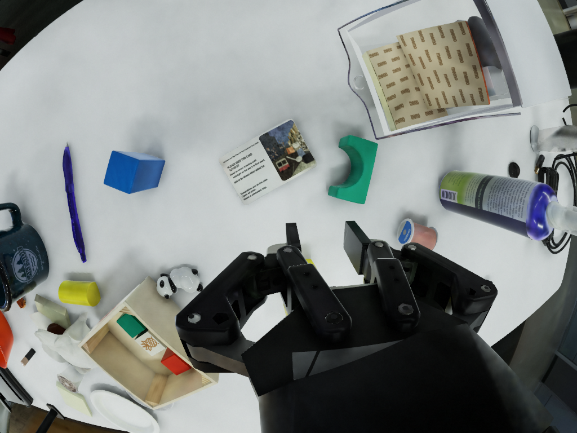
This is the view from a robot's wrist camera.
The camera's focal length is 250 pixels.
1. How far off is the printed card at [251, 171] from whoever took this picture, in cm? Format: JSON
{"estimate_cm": 23.7}
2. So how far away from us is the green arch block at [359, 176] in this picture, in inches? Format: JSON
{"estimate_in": 8.8}
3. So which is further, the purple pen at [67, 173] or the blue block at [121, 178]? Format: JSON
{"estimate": "purple pen"}
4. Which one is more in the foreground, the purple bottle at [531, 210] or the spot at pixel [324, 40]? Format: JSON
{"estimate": "purple bottle at [531, 210]"}
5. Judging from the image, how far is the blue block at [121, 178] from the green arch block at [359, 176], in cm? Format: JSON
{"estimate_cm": 21.0}
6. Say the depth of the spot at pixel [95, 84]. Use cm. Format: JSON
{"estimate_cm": 19.7}
